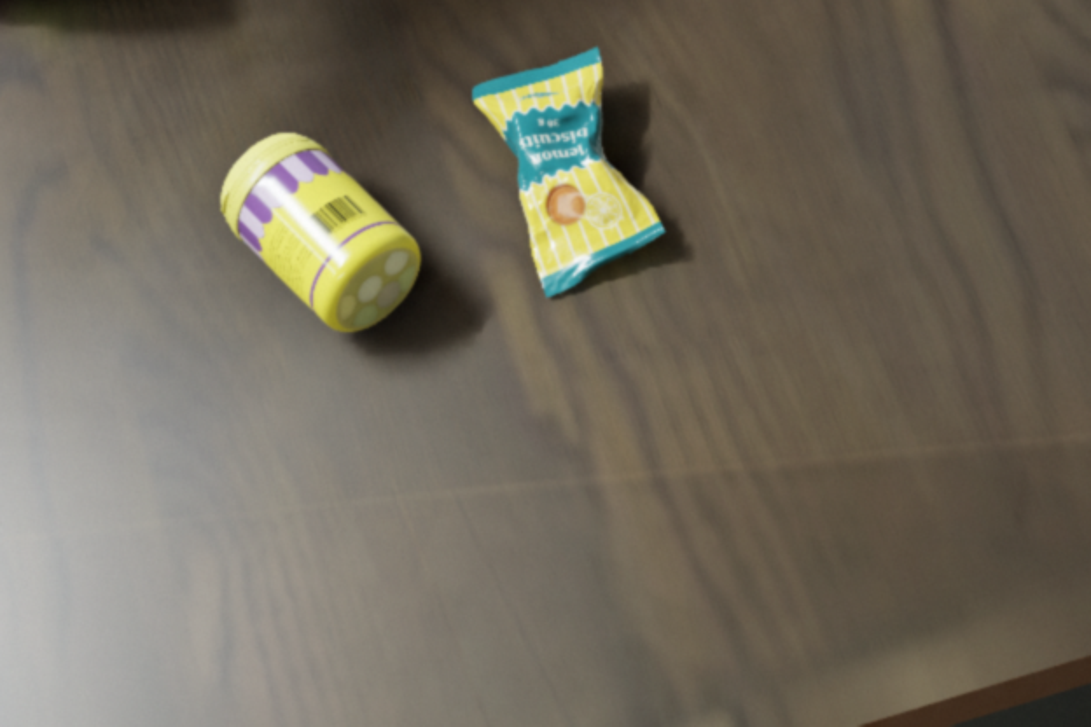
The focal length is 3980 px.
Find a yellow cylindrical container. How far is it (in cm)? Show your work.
Pixel: (340, 282)
Edge pixels: (243, 154), (395, 307)
Size in the image = √((395 - 243)² + (307 - 154)²) = 216 px
Real size ≈ 10.3 cm
Depth = focal length × real size / size in the image = 3980 × 10.3 / 216 = 189.8 cm
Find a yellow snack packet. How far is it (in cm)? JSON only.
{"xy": [567, 109], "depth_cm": 191.4}
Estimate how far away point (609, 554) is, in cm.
180.8
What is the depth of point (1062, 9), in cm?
194.1
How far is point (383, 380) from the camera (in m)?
1.880
